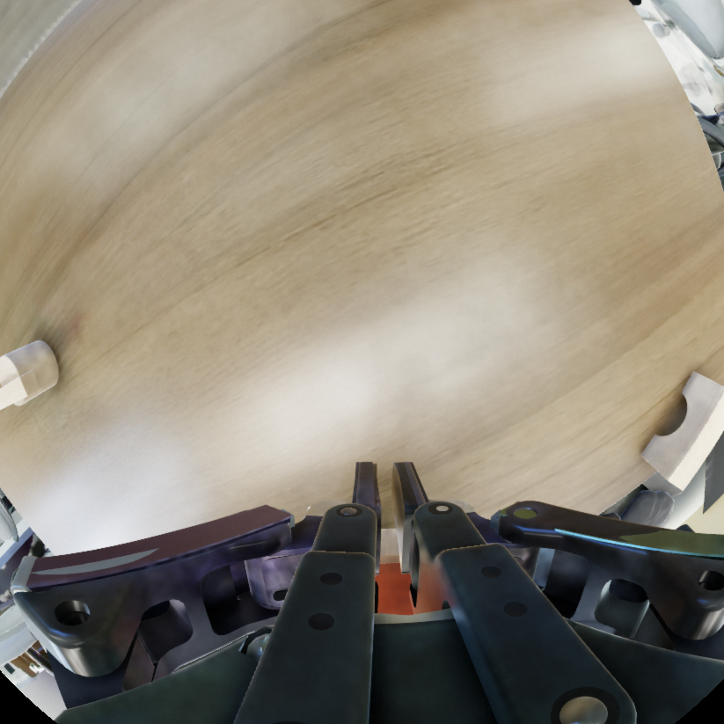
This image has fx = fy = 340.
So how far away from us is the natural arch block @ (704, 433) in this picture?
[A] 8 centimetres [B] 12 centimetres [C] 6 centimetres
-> [B] 12 centimetres
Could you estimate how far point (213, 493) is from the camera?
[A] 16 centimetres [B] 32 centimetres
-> [A] 16 centimetres
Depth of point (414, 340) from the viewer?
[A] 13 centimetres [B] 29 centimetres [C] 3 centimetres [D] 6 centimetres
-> [A] 13 centimetres
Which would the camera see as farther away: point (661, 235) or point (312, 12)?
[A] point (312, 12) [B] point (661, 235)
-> [B] point (661, 235)
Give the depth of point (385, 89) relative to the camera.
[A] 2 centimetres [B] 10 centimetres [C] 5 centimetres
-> [B] 10 centimetres
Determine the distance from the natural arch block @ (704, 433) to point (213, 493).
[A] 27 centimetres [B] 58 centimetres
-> [A] 27 centimetres
